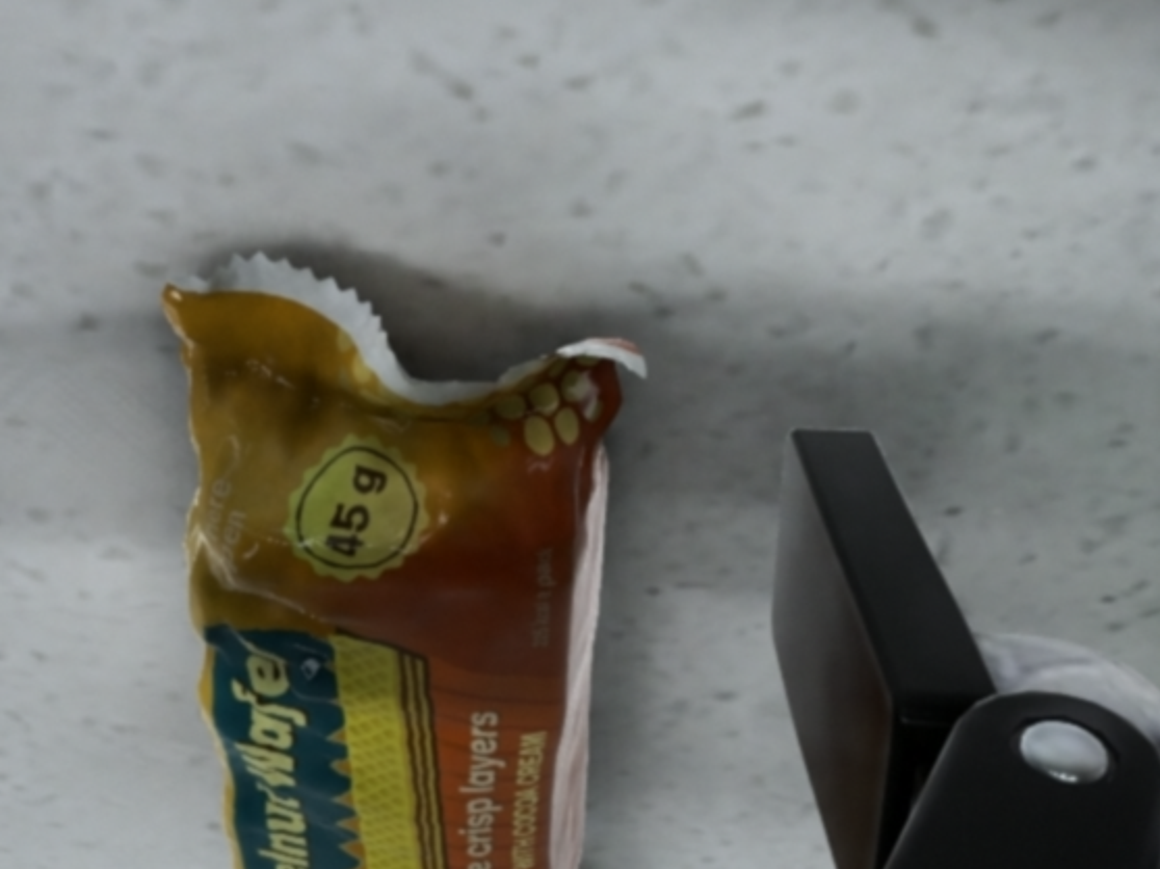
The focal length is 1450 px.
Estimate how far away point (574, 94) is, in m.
0.133
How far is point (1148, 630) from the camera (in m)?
0.181
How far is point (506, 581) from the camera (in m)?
0.136
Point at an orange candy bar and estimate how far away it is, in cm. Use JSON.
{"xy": [339, 685], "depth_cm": 14.6}
